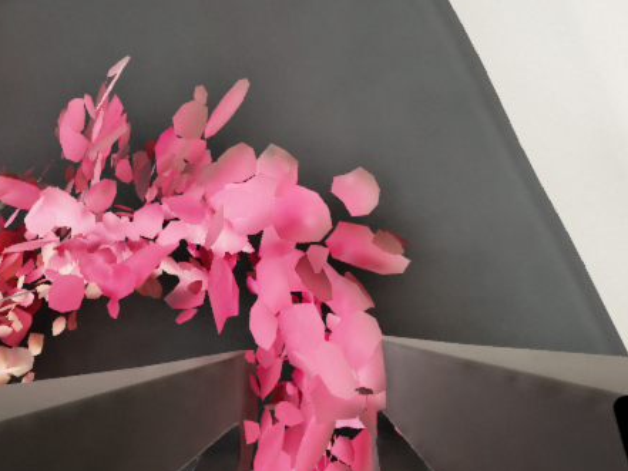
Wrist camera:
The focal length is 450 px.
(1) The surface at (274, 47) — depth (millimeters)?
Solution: 108 mm
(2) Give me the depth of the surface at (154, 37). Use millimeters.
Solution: 109 mm
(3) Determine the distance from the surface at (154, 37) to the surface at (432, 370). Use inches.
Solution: 4.2 in
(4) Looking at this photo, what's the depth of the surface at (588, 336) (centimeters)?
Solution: 9.9 cm
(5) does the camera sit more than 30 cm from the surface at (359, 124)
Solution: no
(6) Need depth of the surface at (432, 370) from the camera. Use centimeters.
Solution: 3.5 cm
